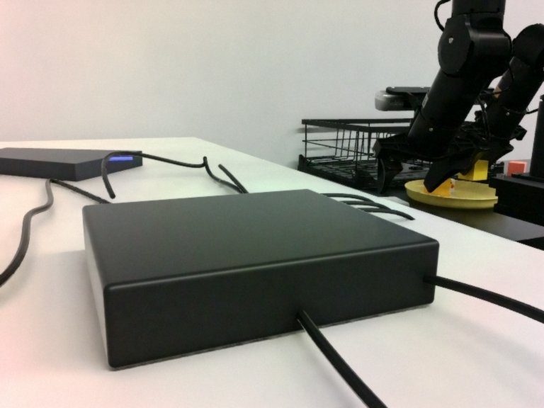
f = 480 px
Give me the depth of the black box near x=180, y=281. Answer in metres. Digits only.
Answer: 0.187
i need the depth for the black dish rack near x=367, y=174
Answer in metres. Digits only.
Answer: 0.978
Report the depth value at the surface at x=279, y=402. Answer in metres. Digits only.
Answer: 0.169
